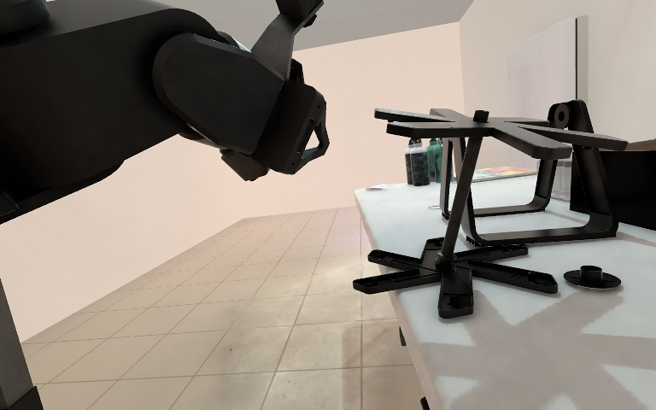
The photo places the dark camouflage bottles at column 417, row 168 at a depth of 1344 millimetres.
Between the black round cap at column 597, row 279 and the colourful illustrated slab at column 498, row 173, the lens is nearest to the black round cap.
The camera sees the black rod at column 444, row 260 at a depth of 435 millimetres.
Relative to the camera, the surface at column 526, row 151 sits at a depth of 265 millimetres.
The distance between the camera and the surface at column 57, row 117 comes out to 128 millimetres.
